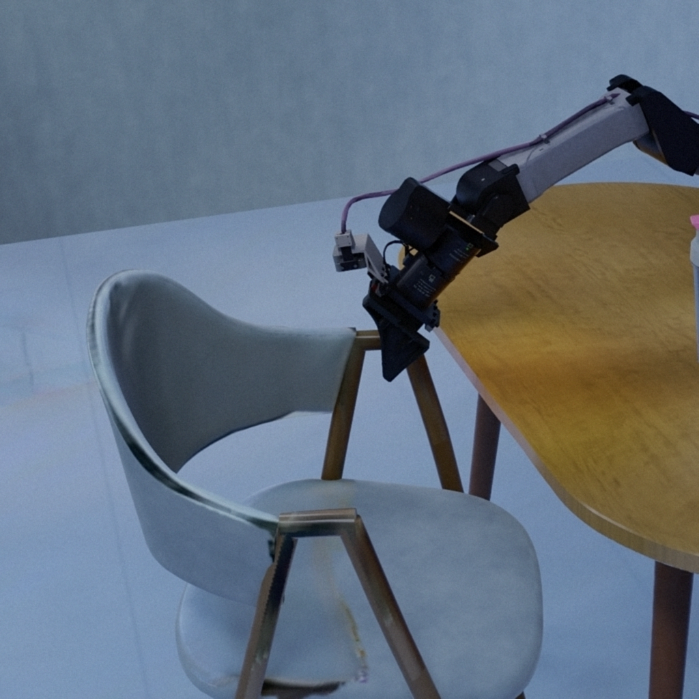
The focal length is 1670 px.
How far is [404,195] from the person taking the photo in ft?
6.594

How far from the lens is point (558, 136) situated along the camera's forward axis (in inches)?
80.37

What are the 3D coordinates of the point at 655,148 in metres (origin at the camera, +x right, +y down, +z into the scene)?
(0.382, -0.251, 2.078)

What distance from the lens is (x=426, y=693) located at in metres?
1.778

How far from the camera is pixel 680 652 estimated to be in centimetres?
189.4

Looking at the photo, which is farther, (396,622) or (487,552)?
(487,552)

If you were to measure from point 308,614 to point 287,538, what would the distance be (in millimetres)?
239

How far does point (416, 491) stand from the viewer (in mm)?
2178

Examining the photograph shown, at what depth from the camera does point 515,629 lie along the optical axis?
1887 mm

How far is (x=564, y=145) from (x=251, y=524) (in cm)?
64.5

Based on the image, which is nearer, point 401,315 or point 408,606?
point 408,606

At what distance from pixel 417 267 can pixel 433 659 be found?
0.495 meters

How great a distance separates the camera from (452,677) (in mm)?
1813

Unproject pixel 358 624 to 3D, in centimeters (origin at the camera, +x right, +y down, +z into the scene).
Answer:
(1.0, 31.5, 190.4)

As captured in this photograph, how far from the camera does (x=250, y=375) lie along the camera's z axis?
2118 mm

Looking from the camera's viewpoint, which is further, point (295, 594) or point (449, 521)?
point (449, 521)

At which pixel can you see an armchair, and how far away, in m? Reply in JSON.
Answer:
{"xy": [319, 570], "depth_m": 2.009}

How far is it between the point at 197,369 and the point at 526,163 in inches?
18.82
